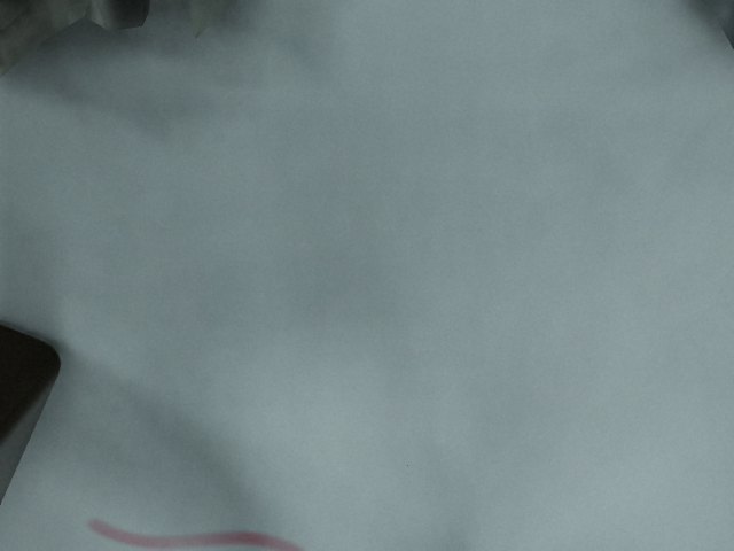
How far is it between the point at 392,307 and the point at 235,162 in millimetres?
24

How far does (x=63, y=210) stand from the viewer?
8.1 centimetres

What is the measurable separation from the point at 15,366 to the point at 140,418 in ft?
0.058

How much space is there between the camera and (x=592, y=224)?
3.14 inches

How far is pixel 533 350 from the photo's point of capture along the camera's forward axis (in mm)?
86

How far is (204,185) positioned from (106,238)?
1.4 cm

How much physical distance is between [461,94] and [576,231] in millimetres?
20

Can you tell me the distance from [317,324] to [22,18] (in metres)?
0.044

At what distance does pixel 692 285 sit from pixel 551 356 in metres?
0.018

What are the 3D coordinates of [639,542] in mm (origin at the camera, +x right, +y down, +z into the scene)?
(37, 36, 98)

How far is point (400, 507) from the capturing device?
97 mm

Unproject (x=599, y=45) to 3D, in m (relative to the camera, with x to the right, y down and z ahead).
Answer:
(0.023, -0.023, 0.072)

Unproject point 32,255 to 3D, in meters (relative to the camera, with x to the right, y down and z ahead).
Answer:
(-0.039, -0.002, 0.084)

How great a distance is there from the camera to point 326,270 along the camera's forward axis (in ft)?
0.273

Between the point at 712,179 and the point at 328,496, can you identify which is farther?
the point at 328,496

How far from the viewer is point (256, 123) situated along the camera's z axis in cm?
7.7

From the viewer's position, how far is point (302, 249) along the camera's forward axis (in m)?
0.082

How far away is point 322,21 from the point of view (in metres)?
0.072

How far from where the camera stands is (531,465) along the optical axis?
0.093 metres

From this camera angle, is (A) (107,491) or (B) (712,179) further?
(A) (107,491)
